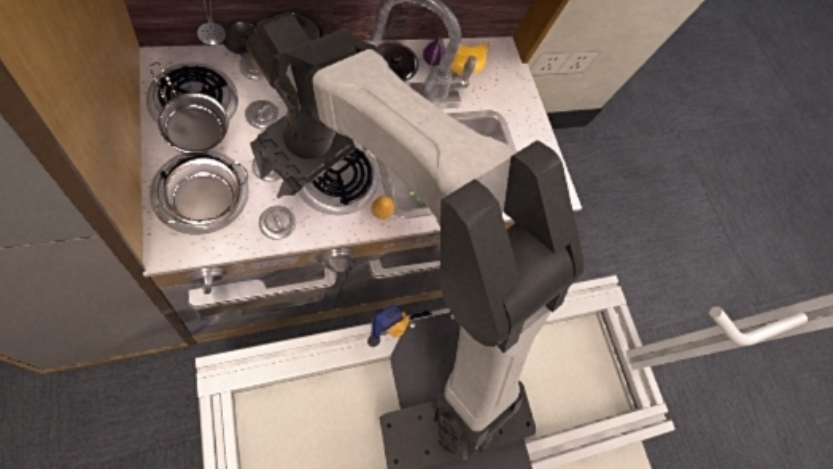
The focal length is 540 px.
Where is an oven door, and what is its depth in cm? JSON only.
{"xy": [224, 296], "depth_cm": 84.5}
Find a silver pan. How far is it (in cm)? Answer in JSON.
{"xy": [196, 193], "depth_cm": 75.7}
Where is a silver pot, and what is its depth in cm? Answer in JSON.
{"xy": [193, 118], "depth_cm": 80.7}
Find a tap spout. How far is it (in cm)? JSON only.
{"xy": [383, 5], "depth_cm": 80.9}
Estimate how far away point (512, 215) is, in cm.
40.2
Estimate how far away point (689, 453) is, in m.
1.372
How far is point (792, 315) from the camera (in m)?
0.540
